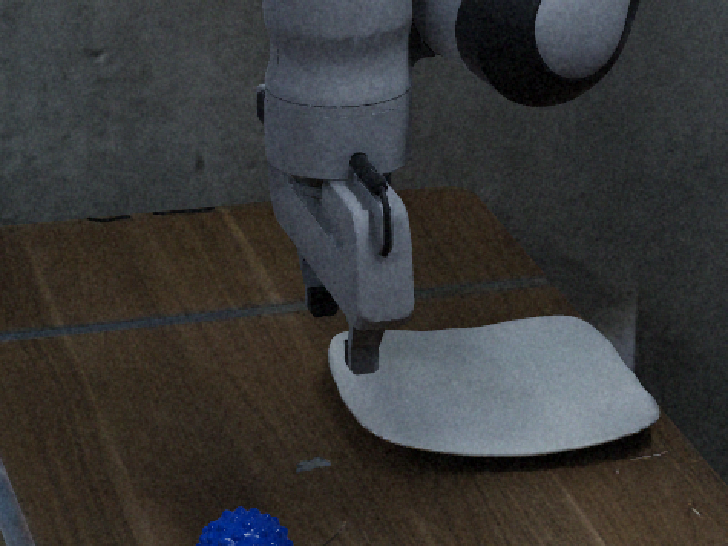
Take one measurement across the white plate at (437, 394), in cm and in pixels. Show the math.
Physical size ≈ 21.6 cm
Opposite edges: (342, 401), (637, 378)
Apparent size = √((637 - 342)² + (401 - 378)²) = 296 px
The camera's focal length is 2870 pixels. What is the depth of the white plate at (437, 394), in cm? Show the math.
Depth = focal length × physical size / apparent size = 2870 × 21.6 / 296 = 209.4 cm
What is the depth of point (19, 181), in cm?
237.3
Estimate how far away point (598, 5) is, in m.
1.624
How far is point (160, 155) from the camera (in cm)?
239.2
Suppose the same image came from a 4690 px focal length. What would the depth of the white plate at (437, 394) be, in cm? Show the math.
Depth = focal length × physical size / apparent size = 4690 × 21.6 / 296 = 342.2 cm
